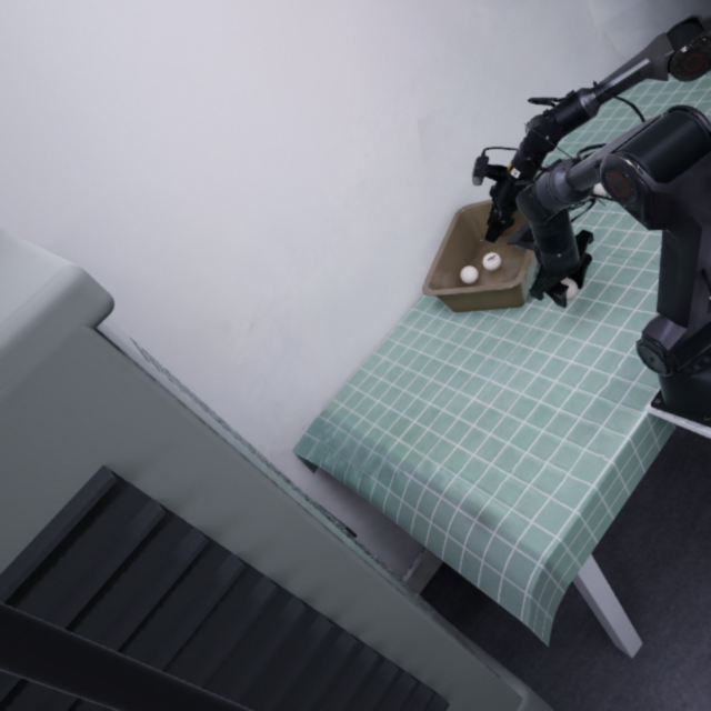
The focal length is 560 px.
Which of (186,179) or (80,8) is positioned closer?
(80,8)

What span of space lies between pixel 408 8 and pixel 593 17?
2.098 ft

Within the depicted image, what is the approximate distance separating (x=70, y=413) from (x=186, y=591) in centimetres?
18.5

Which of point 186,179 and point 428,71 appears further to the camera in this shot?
point 428,71

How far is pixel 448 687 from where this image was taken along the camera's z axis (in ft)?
2.48

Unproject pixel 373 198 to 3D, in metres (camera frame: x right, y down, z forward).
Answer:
(0.039, -0.337, 1.206)

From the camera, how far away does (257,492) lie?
48.7 centimetres

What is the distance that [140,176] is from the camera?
0.92 m

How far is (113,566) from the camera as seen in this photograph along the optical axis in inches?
15.67

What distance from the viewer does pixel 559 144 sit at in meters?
1.48

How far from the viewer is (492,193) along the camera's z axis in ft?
3.81

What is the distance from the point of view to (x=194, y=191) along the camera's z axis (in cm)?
97.9

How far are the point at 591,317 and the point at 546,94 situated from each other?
709 mm

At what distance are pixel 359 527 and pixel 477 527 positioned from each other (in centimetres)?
60.5

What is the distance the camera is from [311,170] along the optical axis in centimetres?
110.1

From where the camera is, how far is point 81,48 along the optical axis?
2.715ft

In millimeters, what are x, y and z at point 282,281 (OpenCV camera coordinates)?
(-146, -148, 1128)

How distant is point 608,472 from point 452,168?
78.8 cm

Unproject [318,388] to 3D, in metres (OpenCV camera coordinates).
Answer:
(-0.083, 0.073, 1.252)

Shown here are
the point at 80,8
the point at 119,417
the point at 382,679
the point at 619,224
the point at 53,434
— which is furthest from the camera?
the point at 619,224

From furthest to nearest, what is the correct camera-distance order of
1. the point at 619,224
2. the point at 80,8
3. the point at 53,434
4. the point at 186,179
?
the point at 619,224, the point at 186,179, the point at 80,8, the point at 53,434

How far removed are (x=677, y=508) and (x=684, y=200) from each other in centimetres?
117.2

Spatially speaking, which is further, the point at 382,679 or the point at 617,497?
the point at 617,497
